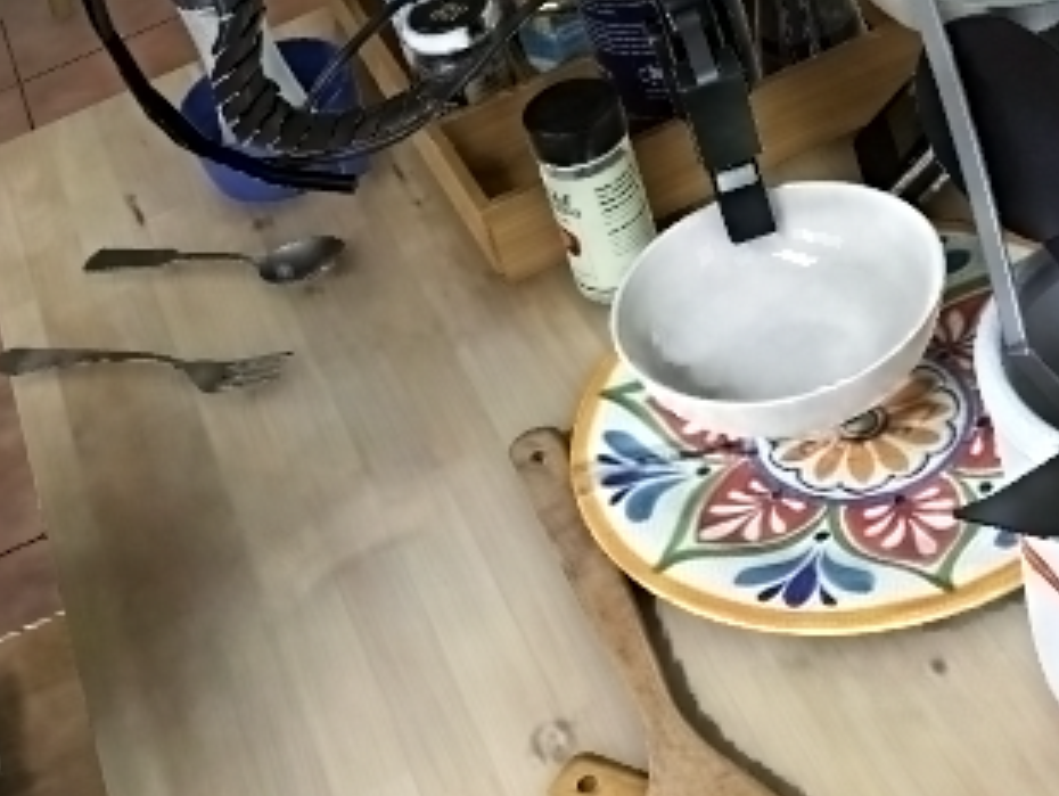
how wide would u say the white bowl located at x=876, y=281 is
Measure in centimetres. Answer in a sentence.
My estimate is 14.4 centimetres.
